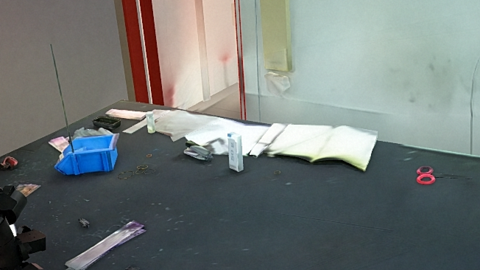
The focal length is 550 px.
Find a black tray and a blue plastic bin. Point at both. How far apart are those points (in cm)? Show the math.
Black tray: pixel (99, 122), depth ≈ 208.4 cm
Blue plastic bin: pixel (103, 144), depth ≈ 183.5 cm
Difference in the image plane ≈ 11.4 cm
Depth difference = 208.4 - 183.5 = 24.9 cm
Straight-line distance = √(difference in the image plane² + depth difference²) = √(11.4² + 24.9²) = 27.4 cm
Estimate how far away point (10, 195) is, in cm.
117.7
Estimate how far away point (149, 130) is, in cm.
202.6
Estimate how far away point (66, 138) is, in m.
2.022
